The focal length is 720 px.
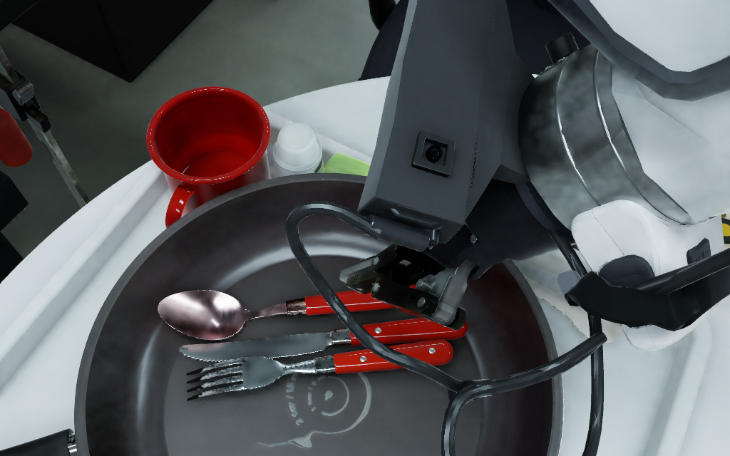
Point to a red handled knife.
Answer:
[279, 346]

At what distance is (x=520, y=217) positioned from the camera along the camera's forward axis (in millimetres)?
322

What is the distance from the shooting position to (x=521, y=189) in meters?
0.312

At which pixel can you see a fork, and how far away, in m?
(345,362), 0.509 m

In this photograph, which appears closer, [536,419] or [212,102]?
[536,419]

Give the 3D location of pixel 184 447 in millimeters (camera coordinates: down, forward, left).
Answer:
(150, 491, 123)

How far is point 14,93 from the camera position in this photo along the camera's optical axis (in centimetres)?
51.8

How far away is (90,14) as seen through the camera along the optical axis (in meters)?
1.459

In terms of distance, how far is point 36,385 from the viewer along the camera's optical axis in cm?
51.5

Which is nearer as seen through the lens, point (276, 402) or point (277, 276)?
point (276, 402)

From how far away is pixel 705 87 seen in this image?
0.225 metres

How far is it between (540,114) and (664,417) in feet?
0.977

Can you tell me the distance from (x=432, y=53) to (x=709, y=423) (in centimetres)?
38.1

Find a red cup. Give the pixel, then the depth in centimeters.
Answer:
(207, 136), 59.9 centimeters

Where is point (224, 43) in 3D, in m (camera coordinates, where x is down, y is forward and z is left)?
(-0.435, 1.685, 0.329)

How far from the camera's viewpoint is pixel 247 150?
2.008 ft

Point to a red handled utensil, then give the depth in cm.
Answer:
(215, 322), 53.4 cm

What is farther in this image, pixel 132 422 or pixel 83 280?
pixel 83 280

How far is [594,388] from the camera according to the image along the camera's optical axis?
0.304 meters

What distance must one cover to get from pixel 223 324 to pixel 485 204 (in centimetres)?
27.2

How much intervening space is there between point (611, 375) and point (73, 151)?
1.301 m
